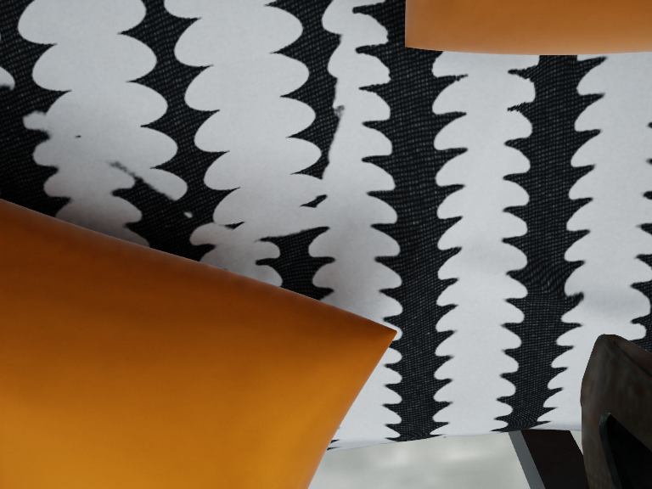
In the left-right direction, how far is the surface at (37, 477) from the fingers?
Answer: Left 0.106 m.
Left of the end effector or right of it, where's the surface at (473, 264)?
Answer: Right.
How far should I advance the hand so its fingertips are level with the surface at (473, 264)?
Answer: 0.195 m.
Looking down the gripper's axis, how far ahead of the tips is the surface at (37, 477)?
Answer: 0.093 m.
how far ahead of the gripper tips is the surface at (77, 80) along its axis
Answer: 0.218 m.
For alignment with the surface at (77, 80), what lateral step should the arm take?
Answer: Left 0.099 m.
